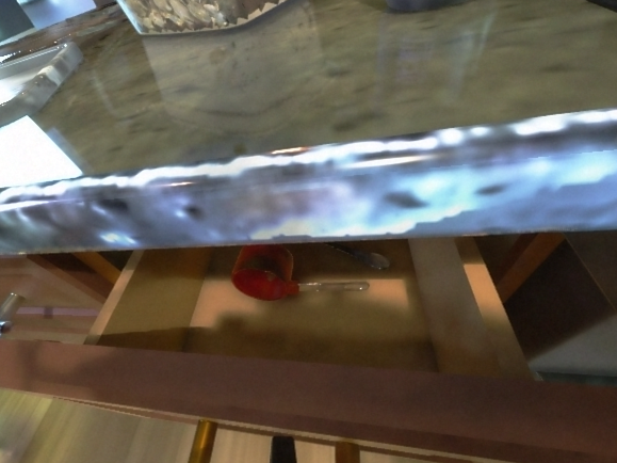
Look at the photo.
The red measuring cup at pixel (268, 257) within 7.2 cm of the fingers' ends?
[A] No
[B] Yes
A
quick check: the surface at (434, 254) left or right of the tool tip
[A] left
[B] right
B
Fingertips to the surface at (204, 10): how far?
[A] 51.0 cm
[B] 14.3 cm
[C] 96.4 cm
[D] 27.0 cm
D
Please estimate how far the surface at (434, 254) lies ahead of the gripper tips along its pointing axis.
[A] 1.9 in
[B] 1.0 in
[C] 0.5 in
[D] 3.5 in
A
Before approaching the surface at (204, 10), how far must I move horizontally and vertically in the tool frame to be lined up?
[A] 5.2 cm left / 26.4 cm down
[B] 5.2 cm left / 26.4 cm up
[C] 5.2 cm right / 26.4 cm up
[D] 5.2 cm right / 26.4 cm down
B
